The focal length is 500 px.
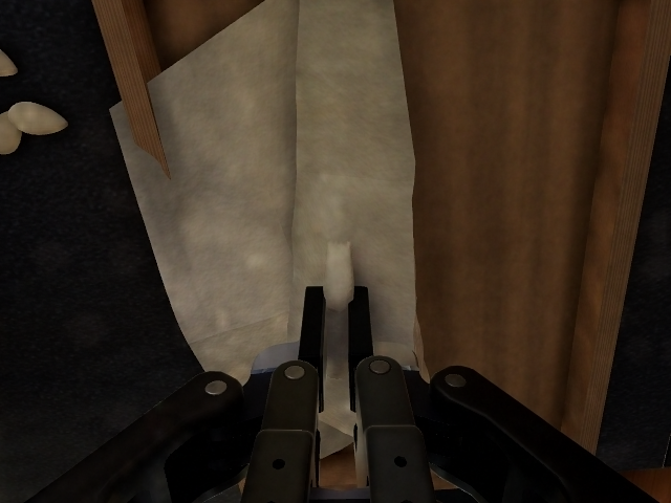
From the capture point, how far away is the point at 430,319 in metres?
0.208

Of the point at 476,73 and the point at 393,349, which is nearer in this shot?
the point at 393,349

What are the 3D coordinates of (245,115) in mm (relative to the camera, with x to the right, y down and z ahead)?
(-28, -43, 158)

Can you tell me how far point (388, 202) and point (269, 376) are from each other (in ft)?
0.192

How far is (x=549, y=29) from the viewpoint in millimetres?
156

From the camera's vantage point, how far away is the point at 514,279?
0.651 feet

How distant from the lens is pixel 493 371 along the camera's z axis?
0.724 feet

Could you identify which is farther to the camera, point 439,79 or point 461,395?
point 439,79

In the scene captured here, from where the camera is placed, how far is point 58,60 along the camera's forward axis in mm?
169

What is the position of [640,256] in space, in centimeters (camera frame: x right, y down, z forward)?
(12.3, 0.2, 20.2)

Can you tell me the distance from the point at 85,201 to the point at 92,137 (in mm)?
26

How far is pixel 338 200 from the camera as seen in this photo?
15.5 centimetres

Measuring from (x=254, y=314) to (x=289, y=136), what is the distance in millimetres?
66

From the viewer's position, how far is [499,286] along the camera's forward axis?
20.0 cm

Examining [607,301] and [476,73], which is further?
[607,301]

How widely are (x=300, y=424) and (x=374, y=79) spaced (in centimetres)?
8.6

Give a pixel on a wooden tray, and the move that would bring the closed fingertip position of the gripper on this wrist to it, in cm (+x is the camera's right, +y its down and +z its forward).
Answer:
[637,72], offset (8.8, -7.3, -2.3)

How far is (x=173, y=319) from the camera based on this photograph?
218mm
